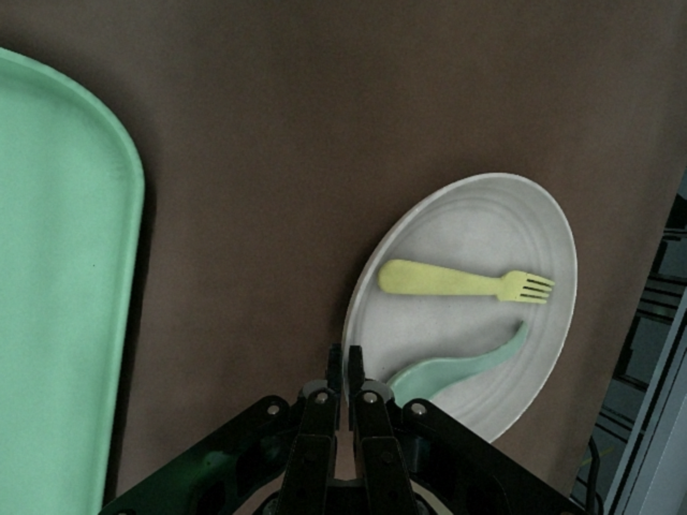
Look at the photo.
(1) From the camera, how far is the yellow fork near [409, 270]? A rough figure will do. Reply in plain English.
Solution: Looks like 0.16 meters.
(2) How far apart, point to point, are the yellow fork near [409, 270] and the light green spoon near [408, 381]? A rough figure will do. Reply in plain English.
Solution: Roughly 0.08 meters.
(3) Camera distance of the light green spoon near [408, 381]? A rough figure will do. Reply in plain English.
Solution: Depth: 0.19 meters.
